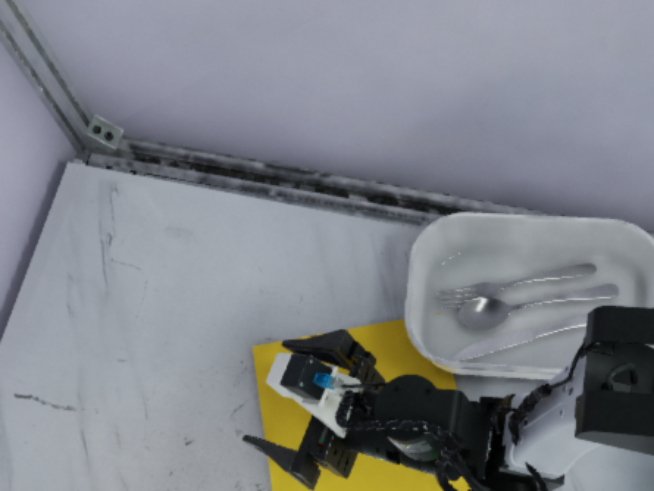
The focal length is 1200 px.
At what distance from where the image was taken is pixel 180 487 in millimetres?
1221

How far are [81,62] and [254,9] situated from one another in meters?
0.28

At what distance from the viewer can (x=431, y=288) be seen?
1269 mm

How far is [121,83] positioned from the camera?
4.404 feet

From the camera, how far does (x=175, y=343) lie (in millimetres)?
1288

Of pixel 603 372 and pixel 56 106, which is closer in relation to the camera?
pixel 603 372

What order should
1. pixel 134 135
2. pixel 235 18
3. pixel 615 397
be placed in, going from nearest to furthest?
1. pixel 615 397
2. pixel 235 18
3. pixel 134 135

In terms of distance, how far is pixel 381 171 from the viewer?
1367 mm

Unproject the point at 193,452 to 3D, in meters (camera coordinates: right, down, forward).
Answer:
(-0.138, 0.213, 1.235)

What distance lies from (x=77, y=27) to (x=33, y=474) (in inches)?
18.27

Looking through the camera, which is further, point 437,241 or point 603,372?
point 437,241

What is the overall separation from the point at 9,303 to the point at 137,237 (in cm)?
17.1

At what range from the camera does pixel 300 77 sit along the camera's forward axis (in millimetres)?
1223

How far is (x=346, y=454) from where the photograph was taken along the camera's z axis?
108.1cm

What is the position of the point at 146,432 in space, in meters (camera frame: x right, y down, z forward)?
(-0.188, 0.196, 1.250)

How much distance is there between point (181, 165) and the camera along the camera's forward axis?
1.43m

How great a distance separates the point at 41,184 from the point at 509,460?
2.290 ft
